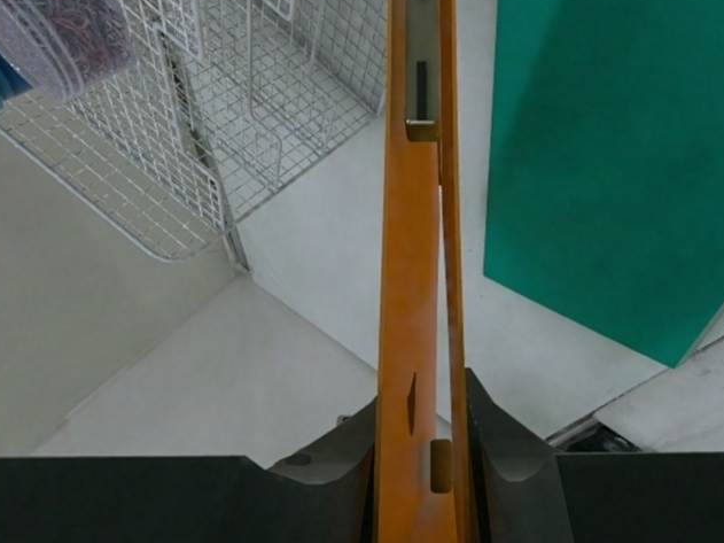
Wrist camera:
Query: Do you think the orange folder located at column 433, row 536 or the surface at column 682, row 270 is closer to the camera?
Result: The orange folder located at column 433, row 536.
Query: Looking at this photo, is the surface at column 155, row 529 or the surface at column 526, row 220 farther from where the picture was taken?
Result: The surface at column 526, row 220.
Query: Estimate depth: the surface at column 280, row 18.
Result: 0.499 metres.
